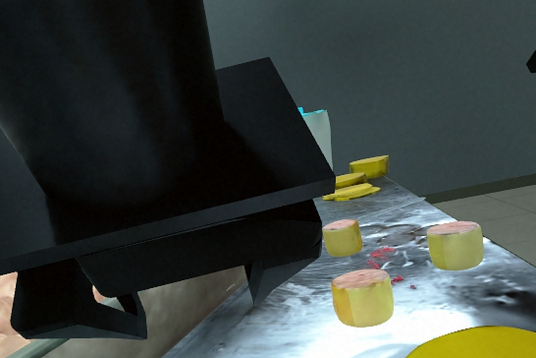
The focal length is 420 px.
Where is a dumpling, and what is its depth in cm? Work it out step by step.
Pixel: (348, 230)
Edges: (324, 241), (361, 234)
Span in pixels = sqrt((361 - 324)^2 + (241 - 234)^2) = 38 px
Physical span: about 3.8 cm
Distance = focal length * physical span / span in pixels = 420 * 3.8 / 38 = 42.0 cm
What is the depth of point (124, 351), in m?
0.253
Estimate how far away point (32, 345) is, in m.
0.186
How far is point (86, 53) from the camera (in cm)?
7.5
